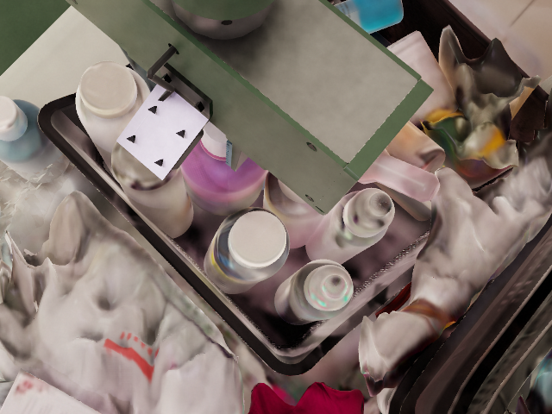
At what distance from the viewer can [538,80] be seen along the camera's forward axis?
1.694 feet

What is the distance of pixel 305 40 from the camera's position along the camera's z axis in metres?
0.22

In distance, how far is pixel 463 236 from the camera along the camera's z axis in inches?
19.69

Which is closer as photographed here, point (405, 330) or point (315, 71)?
point (315, 71)

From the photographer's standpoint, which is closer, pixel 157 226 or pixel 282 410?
pixel 282 410

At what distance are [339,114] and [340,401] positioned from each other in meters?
0.34

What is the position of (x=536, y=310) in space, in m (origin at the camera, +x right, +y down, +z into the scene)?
(0.184, 0.073, 0.458)

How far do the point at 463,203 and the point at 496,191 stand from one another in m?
0.06

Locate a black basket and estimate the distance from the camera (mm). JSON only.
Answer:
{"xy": [477, 347], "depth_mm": 505}

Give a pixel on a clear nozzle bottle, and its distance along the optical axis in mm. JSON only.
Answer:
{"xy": [308, 304], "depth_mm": 476}

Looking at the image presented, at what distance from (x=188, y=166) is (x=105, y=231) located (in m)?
0.17

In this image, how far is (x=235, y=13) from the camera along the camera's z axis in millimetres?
190

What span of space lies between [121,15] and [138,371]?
0.33 m

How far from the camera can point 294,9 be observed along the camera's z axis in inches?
8.62

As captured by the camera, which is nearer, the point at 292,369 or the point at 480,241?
the point at 292,369

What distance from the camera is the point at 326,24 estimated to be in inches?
8.62

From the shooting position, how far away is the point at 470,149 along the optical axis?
1.711ft

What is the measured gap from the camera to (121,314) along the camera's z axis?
19.78 inches

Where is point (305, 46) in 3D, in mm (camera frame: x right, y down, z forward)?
(10, -54, 217)
